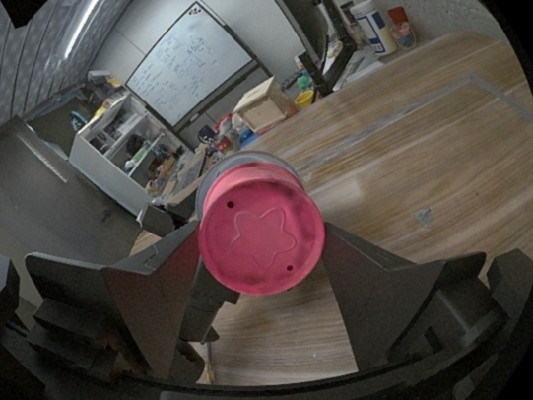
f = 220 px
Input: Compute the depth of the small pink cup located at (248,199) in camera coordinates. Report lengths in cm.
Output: Its depth is about 10.0 centimeters.
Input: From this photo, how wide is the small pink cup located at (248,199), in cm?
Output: It measures about 5.8 centimeters.
